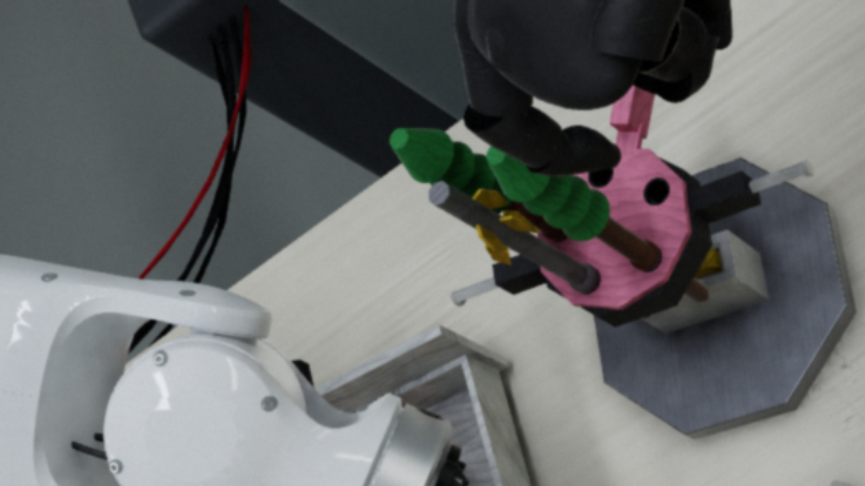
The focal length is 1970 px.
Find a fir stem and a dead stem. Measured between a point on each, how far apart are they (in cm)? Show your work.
Fir stem: pixel (556, 196), depth ~ 80.3 cm
Dead stem: pixel (504, 227), depth ~ 83.2 cm
Gap across the image ~ 2.4 cm
Depth gap = 83.2 - 80.3 = 2.9 cm
Distance = sqrt(gap across the image**2 + depth gap**2) = sqrt(2.4**2 + 2.9**2) = 3.8 cm
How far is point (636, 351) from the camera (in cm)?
101.3
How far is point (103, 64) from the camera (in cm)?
236.3
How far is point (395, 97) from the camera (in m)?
1.58
